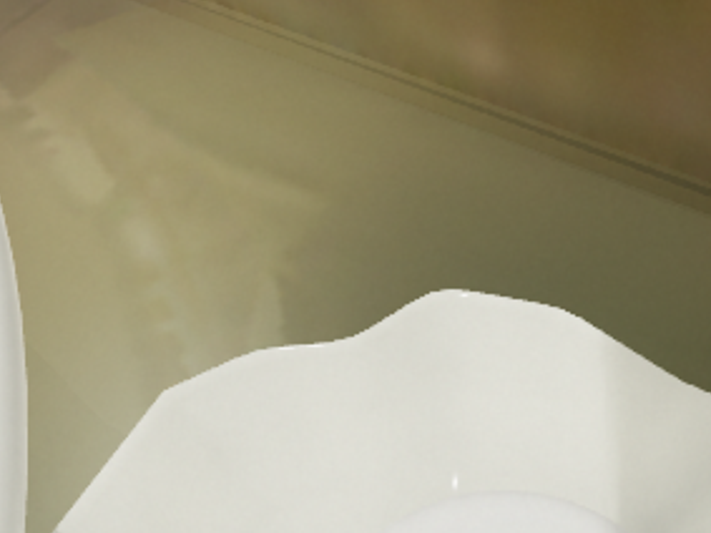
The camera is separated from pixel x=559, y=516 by 7.9 centimeters.
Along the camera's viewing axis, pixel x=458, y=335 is 10.9 centimeters out.
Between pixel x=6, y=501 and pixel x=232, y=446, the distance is 2.9 centimeters.
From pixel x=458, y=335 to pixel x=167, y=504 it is 4.4 centimeters.
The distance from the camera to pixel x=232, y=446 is 10.9 centimeters.
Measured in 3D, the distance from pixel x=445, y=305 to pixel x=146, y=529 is 4.8 centimeters.
